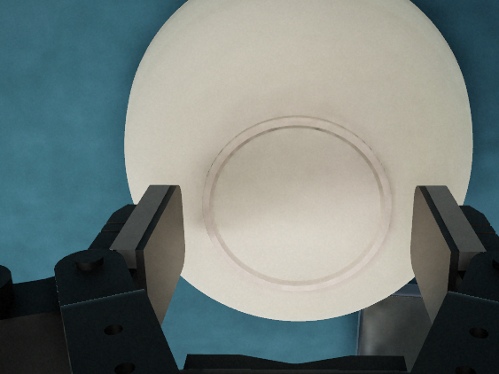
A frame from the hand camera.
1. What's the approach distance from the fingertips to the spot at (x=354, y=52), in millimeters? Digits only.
22
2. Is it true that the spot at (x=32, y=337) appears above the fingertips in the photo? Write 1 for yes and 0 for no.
0
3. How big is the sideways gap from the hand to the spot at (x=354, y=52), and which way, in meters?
0.014 to the right
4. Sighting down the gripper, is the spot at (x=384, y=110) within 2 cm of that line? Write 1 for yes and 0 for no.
0
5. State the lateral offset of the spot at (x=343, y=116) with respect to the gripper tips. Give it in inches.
0.4 to the right
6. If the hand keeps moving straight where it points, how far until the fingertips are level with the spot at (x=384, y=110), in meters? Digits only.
0.016
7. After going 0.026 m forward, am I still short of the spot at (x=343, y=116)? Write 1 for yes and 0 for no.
0
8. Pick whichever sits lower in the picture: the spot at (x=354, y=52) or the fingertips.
the fingertips
